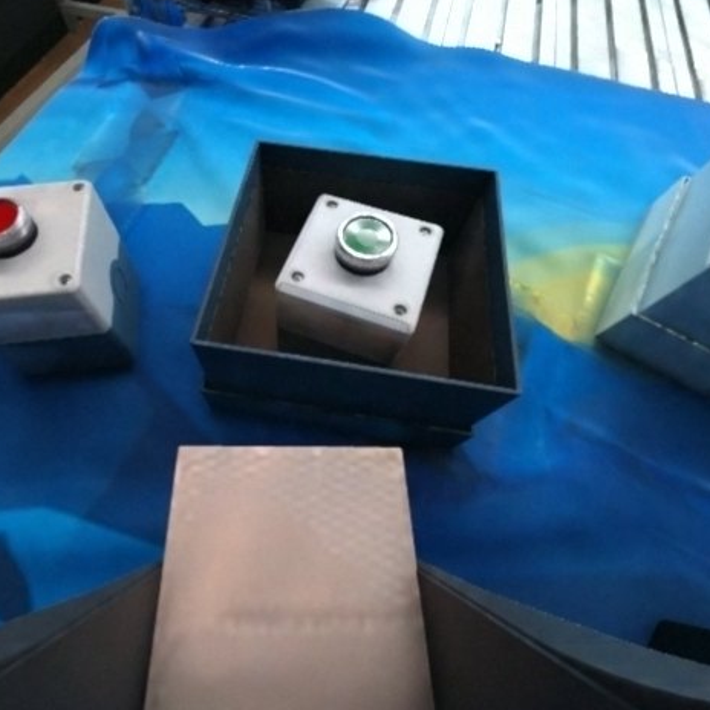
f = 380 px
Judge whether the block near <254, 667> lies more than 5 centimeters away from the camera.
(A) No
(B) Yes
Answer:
B
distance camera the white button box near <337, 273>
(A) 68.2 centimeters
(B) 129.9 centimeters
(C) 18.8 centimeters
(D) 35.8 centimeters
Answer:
C
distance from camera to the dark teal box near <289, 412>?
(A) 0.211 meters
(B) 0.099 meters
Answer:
A
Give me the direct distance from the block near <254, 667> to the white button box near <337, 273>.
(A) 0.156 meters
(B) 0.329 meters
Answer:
A
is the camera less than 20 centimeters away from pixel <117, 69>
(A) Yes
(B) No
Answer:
B
